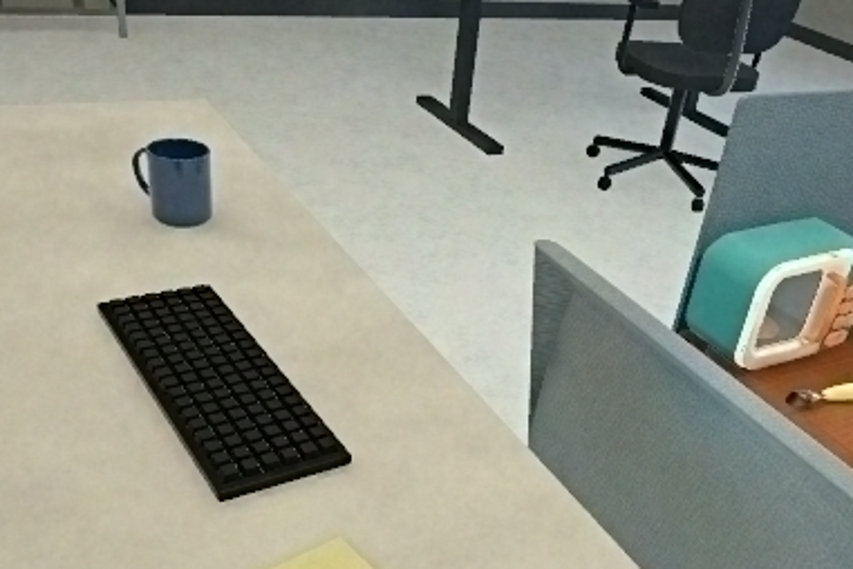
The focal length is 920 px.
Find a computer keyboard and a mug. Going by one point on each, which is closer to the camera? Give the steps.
Computer keyboard: at (175, 359), depth ~ 94.1 cm
Mug: at (186, 171), depth ~ 118.1 cm
Depths: 94.1 < 118.1
Closer: computer keyboard
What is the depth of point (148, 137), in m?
1.468
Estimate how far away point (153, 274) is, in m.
1.116
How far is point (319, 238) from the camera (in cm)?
125.7
